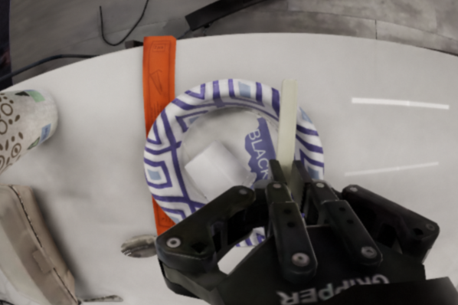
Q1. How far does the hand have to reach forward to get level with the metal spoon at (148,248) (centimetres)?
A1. Approximately 5.0 cm.

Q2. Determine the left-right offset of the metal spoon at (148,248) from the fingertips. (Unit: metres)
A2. Left by 0.146 m.

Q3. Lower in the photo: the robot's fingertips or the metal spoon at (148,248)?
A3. The metal spoon at (148,248).

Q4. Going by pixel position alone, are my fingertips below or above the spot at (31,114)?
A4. Below.

